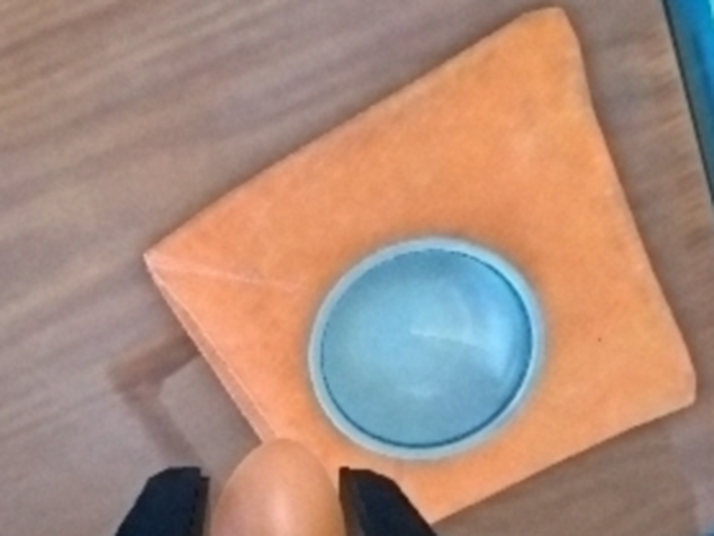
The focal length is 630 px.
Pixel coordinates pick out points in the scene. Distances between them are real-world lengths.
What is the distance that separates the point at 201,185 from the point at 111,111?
0.122ft

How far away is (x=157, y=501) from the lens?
0.125 metres

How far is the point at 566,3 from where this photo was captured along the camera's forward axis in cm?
21.4

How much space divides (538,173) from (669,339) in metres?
0.077

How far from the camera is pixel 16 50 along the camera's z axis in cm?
18.4

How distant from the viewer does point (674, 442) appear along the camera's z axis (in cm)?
25.7

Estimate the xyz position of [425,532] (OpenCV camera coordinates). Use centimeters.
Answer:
(1.2, 5.2, 12.5)

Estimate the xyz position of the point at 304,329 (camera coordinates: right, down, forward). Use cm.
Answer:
(-2.0, 2.1, 21.3)

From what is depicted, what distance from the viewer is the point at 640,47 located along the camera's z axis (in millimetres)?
221

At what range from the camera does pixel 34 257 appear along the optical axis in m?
0.198

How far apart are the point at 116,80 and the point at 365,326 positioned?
0.114 m

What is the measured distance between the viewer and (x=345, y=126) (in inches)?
7.89

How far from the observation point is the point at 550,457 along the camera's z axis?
241 mm

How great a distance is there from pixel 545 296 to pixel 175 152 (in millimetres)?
133
